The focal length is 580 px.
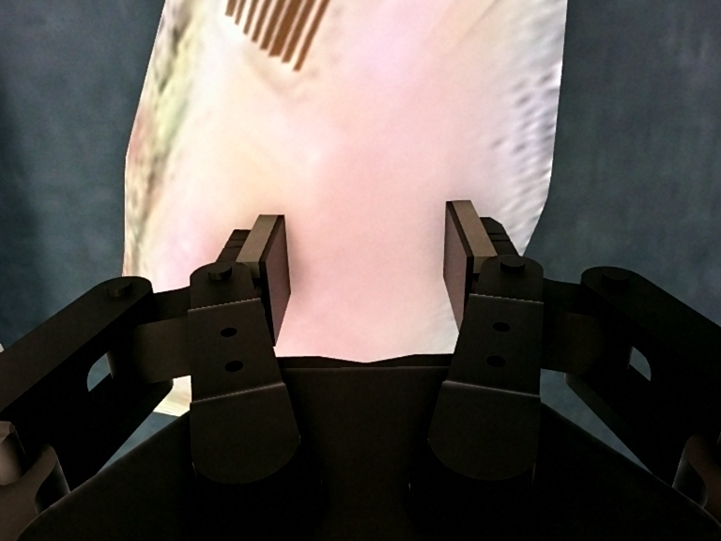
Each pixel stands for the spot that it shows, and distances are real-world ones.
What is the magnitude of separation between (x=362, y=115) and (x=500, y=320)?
0.071m

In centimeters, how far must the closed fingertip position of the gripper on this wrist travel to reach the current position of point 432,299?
2.5

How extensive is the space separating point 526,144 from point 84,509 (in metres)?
0.130

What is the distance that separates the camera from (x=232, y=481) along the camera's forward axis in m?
0.060

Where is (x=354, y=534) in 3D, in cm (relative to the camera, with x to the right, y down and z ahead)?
(-0.1, 2.9, 6.4)

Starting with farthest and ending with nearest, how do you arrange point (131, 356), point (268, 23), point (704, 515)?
point (268, 23)
point (131, 356)
point (704, 515)

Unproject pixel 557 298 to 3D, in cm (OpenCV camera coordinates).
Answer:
(3.9, 0.5, 11.5)

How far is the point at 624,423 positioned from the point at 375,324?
7.4 cm

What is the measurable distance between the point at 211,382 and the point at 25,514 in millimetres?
29

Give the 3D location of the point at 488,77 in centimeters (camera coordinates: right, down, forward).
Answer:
(3.2, -4.8, 14.4)

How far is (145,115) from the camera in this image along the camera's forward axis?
15.3 centimetres

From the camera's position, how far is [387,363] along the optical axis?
0.304 feet

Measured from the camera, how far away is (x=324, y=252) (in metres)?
0.152

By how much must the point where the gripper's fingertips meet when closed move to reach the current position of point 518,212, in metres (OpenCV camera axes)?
(0.042, -0.008, 0.004)

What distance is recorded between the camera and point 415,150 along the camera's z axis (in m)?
0.145

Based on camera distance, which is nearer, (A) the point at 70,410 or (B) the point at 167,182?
(A) the point at 70,410

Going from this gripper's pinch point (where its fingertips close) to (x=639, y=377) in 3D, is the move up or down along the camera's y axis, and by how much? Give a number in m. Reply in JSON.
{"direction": "down", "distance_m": 0.029}

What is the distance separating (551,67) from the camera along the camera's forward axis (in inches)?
5.88

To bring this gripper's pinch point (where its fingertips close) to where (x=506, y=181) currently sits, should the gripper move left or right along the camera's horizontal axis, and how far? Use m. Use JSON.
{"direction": "right", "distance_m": 0.037}

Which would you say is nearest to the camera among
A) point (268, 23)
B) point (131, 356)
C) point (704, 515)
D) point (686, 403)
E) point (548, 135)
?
point (704, 515)

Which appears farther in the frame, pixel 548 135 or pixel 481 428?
pixel 548 135

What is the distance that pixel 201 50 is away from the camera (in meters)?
0.140

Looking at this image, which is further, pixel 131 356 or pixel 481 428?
pixel 131 356

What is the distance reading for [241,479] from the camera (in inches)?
2.38

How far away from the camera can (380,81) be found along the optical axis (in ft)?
0.453

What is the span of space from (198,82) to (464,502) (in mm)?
118

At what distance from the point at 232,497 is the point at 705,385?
69mm
